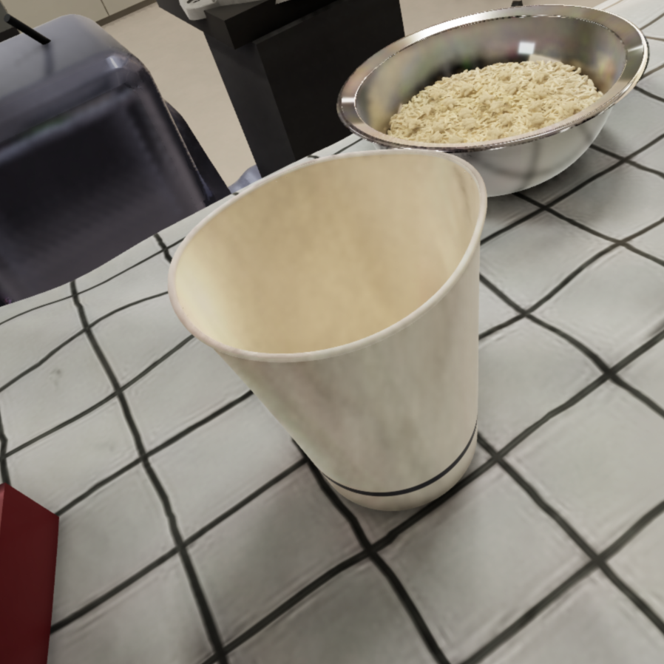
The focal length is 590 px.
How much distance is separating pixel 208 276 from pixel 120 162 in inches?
14.50

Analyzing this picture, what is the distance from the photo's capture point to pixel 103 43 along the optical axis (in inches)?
18.33

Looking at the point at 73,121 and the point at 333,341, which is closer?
the point at 333,341

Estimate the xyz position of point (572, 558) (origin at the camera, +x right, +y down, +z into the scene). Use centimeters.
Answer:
(6.3, 5.9, 15.7)

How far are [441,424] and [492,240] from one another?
11.5 cm

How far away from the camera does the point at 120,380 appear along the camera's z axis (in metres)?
0.243

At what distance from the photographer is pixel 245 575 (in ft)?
0.576

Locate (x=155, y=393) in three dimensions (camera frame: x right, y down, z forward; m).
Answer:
(-0.069, 0.024, 0.233)

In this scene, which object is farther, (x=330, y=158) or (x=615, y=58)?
(x=615, y=58)

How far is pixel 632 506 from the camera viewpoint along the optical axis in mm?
162

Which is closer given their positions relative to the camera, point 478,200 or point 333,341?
point 478,200

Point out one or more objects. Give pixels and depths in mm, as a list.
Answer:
- white paper cup [346, 265]: 184 mm

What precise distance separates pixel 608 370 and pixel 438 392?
83mm

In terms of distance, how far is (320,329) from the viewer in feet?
0.637

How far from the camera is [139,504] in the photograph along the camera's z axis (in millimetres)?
202

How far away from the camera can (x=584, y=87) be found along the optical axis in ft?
0.874

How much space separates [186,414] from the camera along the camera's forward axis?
22.3cm

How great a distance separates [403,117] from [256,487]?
0.196m
